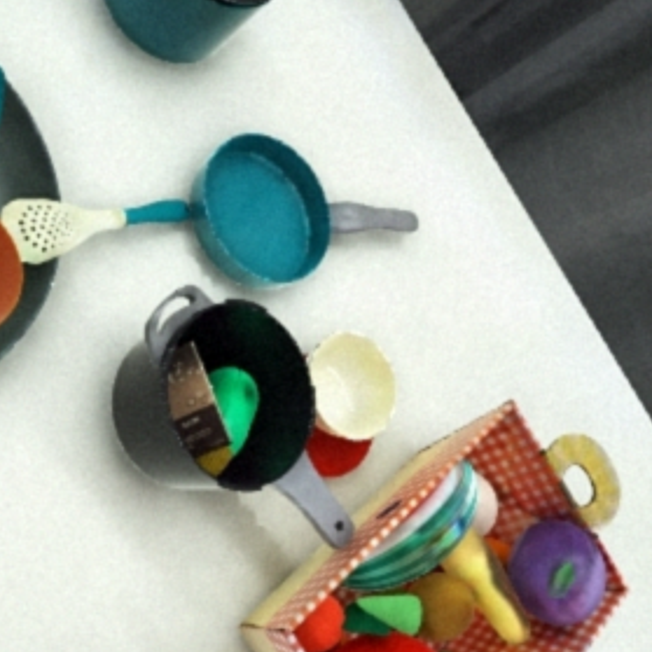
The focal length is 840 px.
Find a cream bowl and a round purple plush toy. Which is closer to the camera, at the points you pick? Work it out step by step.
Cream bowl: at (363, 410), depth: about 64.5 cm
Round purple plush toy: at (552, 573), depth: about 58.2 cm
Compare the depths: 58.2 < 64.5
Closer to the camera: round purple plush toy
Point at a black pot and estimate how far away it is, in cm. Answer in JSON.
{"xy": [160, 456], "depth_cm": 50.8}
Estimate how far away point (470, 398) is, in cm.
73.0
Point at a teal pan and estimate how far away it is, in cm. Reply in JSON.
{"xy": [248, 213], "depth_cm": 63.6}
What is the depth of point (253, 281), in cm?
61.1
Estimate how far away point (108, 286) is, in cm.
57.2
